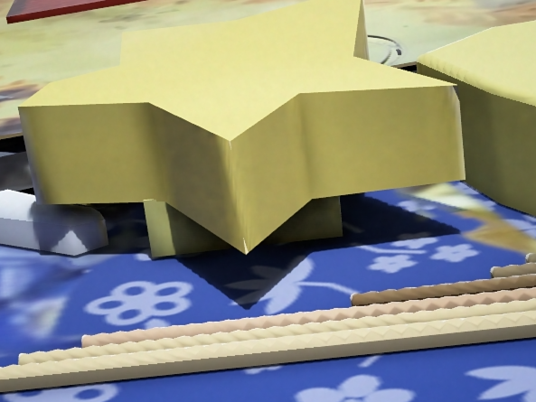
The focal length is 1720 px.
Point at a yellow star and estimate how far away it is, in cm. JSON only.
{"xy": [242, 126], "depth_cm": 28.6}
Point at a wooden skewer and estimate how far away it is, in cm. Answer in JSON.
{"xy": [233, 358], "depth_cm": 27.1}
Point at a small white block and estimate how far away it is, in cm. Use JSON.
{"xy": [20, 216], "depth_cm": 33.3}
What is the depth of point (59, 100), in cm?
31.6
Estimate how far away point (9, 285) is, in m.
0.32
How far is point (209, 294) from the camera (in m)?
0.30
